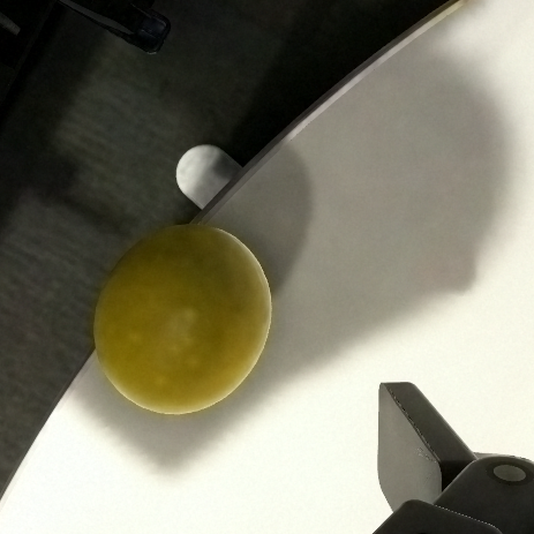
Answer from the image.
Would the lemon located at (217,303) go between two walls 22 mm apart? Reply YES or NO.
NO.
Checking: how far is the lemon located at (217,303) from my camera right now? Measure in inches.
That's 8.1 in.
